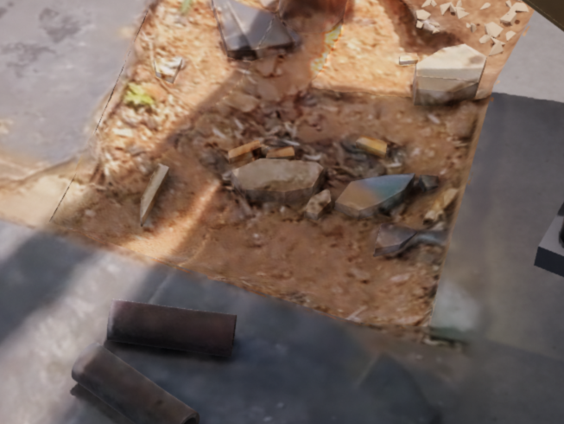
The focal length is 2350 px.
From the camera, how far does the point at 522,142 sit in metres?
1.63

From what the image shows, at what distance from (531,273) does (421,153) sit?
0.14 m

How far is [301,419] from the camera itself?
1441mm

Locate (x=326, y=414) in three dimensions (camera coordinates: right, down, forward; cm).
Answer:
(2.7, 12.4, 144.5)

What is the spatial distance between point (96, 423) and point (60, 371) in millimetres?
47

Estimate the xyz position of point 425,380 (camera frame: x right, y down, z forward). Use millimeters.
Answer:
(90, 105, 1471)

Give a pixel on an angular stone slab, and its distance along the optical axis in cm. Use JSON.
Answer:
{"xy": [359, 203], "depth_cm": 159.8}

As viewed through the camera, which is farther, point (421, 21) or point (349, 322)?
point (421, 21)

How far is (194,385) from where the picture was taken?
57.17 inches

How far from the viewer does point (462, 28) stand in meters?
1.73

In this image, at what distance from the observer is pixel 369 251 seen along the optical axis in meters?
1.58

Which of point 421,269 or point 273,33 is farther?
point 273,33

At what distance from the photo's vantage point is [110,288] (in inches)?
59.16

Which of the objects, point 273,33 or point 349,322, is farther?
point 273,33

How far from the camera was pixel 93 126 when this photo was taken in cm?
160.6

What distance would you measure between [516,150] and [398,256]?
0.399 feet

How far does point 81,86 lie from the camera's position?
1633 millimetres

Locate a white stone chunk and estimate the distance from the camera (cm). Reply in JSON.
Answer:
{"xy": [465, 68], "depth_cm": 167.2}

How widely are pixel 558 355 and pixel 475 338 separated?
2.10 inches

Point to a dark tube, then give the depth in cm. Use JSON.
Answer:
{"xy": [181, 333], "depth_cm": 145.2}
